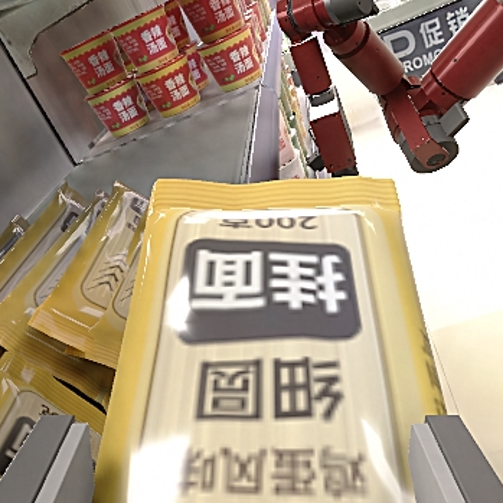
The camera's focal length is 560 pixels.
[INFO] more distant: the red noodle tub at (103, 74) or the yellow packet at (110, 238): the red noodle tub
[INFO] the red noodle tub at (103, 74) aperture needed: 9.4 cm
